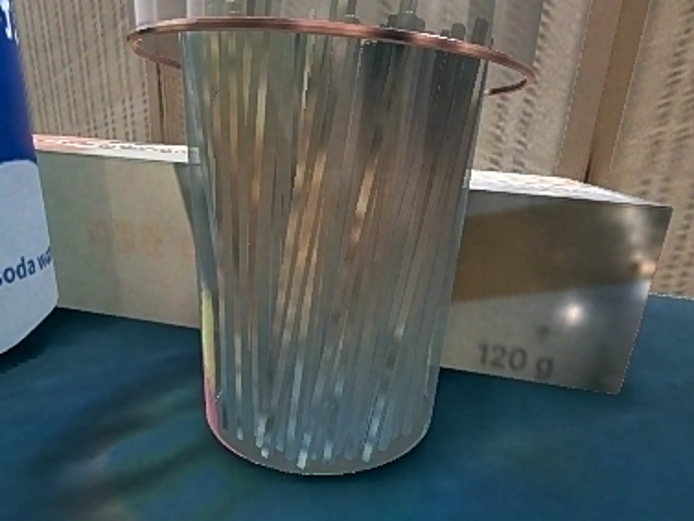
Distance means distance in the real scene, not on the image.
I want to know how far the point at column 186, row 459 is from the point at column 667, row 474. -> Approximately 82 mm.
Does the gap between the lens and the point at column 667, row 474 exceed 100 mm? Answer yes or no. -> No.
what is distance between the point at column 525, row 479 and the point at column 74, row 301 -> Approximately 123 mm.
Depth estimate for the point at column 470, row 238, please. -> Approximately 99 mm.
The point at column 516, row 455 and the point at column 470, row 238: distance? -> Approximately 45 mm.
What depth does the camera see the point at column 135, row 173 at? -> Approximately 115 mm.
